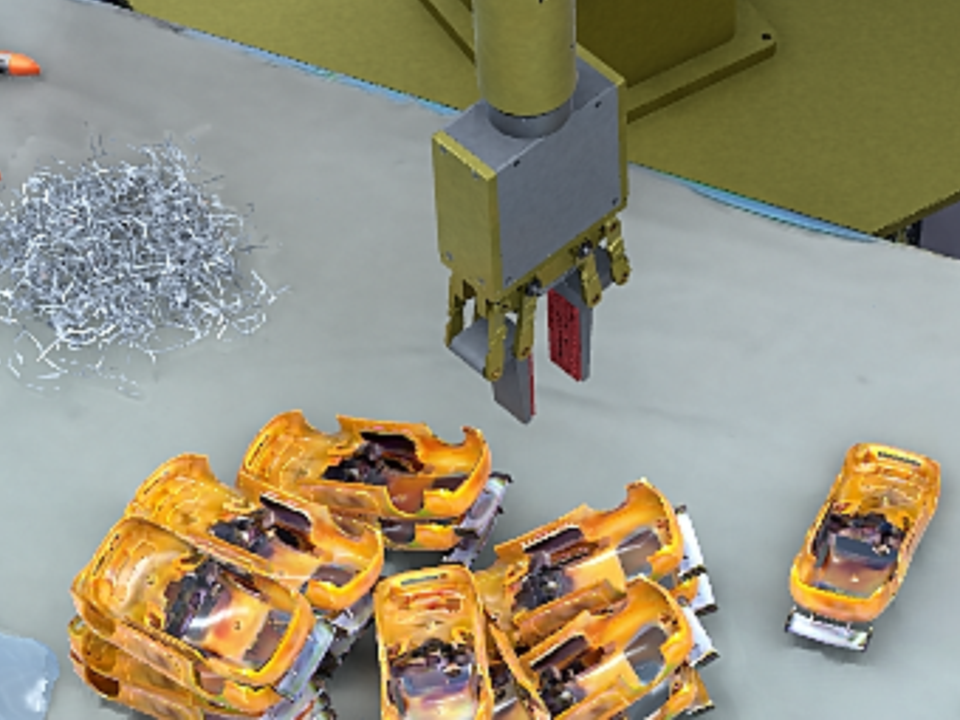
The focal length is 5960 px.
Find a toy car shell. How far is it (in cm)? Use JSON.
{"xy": [153, 563], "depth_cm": 297.3}
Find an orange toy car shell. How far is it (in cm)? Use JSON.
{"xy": [351, 458], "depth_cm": 306.2}
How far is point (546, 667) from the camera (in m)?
2.983
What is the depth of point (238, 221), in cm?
322.7
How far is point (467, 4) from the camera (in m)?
3.888
